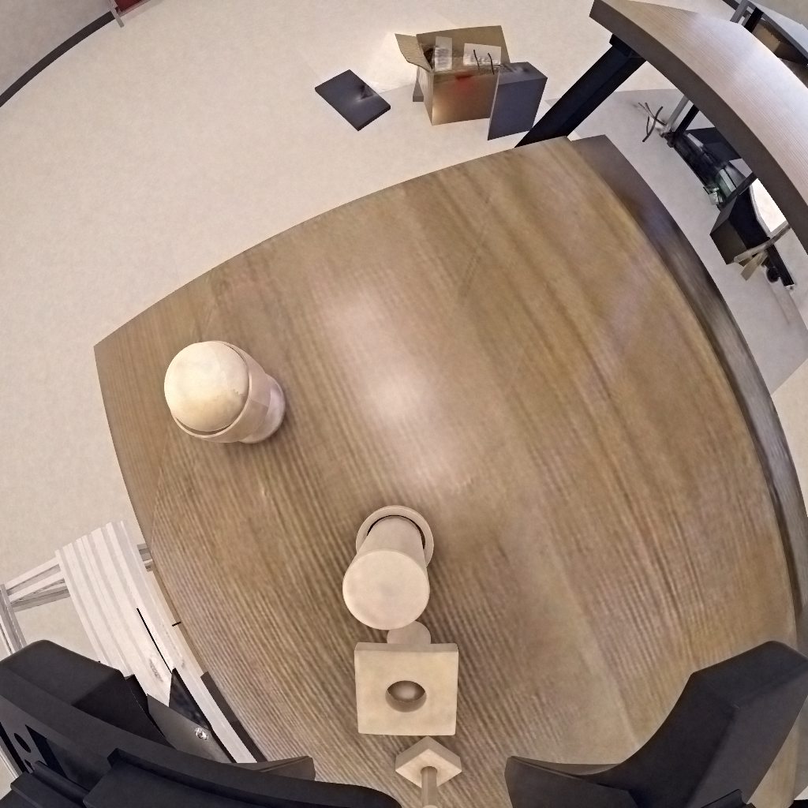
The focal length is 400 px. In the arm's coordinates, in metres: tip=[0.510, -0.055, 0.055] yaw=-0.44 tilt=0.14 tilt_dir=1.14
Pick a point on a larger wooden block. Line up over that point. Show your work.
Larger wooden block: at (374, 702)
Where the gripper would land: (410, 723)
Offset right in the picture ≈ -0.014 m
Offset up in the picture ≈ 0.012 m
Picture right, in the arm's axes = (cos(yaw), sin(yaw)) = (cos(-0.44), sin(-0.44)) = (0.905, -0.426)
Picture up, in the arm's axes = (-sin(yaw), cos(yaw)) = (0.426, 0.905)
Move = offset right × picture right + offset up × picture up = -0.014 × (0.905, -0.426) + 0.012 × (0.426, 0.905) = (-0.008, 0.017) m
Target = tip + move = (0.510, -0.055) + (-0.008, 0.017) = (0.502, -0.038) m
Length of the move = √((-0.008)² + 0.017²) = 0.019 m
Already lined up (within 0.02 m)? 0.019 < 0.02, so yes
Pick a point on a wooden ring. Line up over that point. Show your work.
Wooden ring: at (378, 514)
Where the gripper would land: (410, 723)
Offset right in the picture ≈ -0.015 m
Offset up in the picture ≈ 0.091 m
Picture right, in the arm's axes = (cos(yaw), sin(yaw)) = (cos(-0.44), sin(-0.44)) = (0.905, -0.426)
Picture up, in the arm's axes = (-sin(yaw), cos(yaw)) = (0.426, 0.905)
Move = offset right × picture right + offset up × picture up = -0.015 × (0.905, -0.426) + 0.091 × (0.426, 0.905) = (0.025, 0.089) m
Target = tip + move = (0.510, -0.055) + (0.025, 0.089) = (0.535, 0.034) m
Length of the move = √(0.025² + 0.089²) = 0.092 m
Already lined up (within 0.02 m)? 0.092 ≥ 0.02, so no
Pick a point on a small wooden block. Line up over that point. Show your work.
Small wooden block: at (430, 752)
Where the gripper would land: (410, 723)
Offset right in the picture ≈ 0.012 m
Offset up in the picture ≈ -0.060 m
Picture right, in the arm's axes = (cos(yaw), sin(yaw)) = (cos(-0.44), sin(-0.44)) = (0.905, -0.426)
Picture up, in the arm's axes = (-sin(yaw), cos(yaw)) = (0.426, 0.905)
Move = offset right × picture right + offset up × picture up = 0.012 × (0.905, -0.426) + (-0.060) × (0.426, 0.905) = (-0.015, -0.059) m
Target = tip + move = (0.510, -0.055) + (-0.015, -0.059) = (0.495, -0.114) m
Length of the move = √((-0.015)² + (-0.059)²) = 0.061 m
Already lined up (within 0.02 m)? 0.061 ≥ 0.02, so no
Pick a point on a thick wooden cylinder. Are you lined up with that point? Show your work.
Thick wooden cylinder: at (390, 563)
Where the gripper would land: (410, 723)
Offset right in the picture ≈ -0.006 m
Offset up in the picture ≈ 0.082 m
Picture right, in the arm's axes = (cos(yaw), sin(yaw)) = (cos(-0.44), sin(-0.44)) = (0.905, -0.426)
Picture up, in the arm's axes = (-sin(yaw), cos(yaw)) = (0.426, 0.905)
Move = offset right × picture right + offset up × picture up = -0.006 × (0.905, -0.426) + 0.082 × (0.426, 0.905) = (0.030, 0.077) m
Target = tip + move = (0.510, -0.055) + (0.030, 0.077) = (0.540, 0.022) m
Length of the move = √(0.030² + 0.077²) = 0.083 m
Lined up (within 0.02 m)? 0.083 ≥ 0.02, so no
